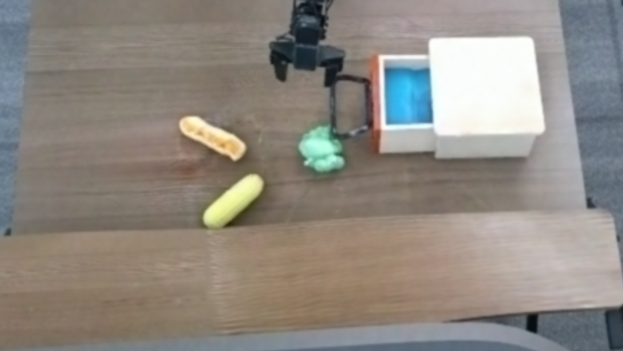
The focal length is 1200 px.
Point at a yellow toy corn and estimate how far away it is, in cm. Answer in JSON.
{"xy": [241, 193], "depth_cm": 165.7}
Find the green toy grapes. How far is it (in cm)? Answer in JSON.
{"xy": [319, 144], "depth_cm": 169.1}
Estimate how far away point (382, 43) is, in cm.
182.4
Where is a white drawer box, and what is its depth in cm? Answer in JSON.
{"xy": [497, 83], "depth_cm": 169.5}
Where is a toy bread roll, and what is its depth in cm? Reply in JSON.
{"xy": [220, 135], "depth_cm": 170.2}
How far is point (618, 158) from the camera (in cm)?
256.3
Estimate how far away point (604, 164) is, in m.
2.554
